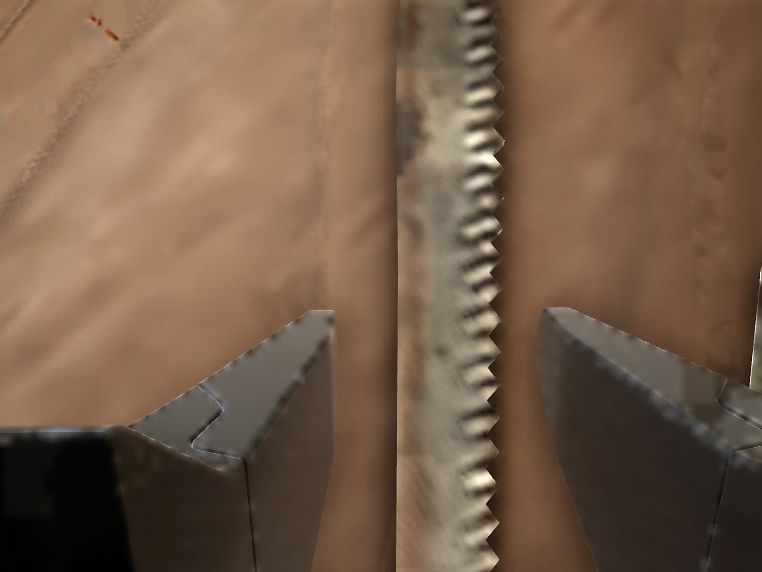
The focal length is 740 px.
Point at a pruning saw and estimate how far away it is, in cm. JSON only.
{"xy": [437, 56], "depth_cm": 13.8}
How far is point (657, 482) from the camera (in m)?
0.074
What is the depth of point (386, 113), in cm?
14.6
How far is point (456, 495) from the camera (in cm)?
11.8
